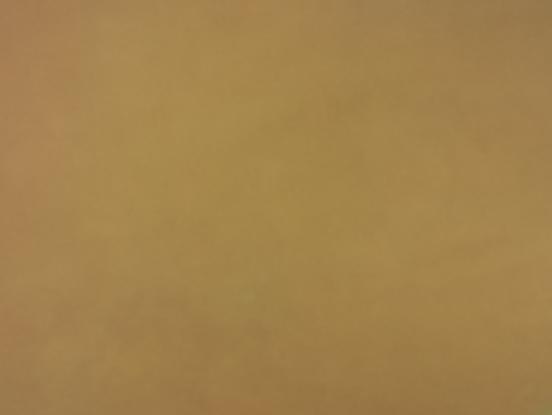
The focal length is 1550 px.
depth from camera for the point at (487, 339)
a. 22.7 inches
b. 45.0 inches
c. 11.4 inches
c
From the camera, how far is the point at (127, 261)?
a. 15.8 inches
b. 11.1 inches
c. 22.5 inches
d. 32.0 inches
b
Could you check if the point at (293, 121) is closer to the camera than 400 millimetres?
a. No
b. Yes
b
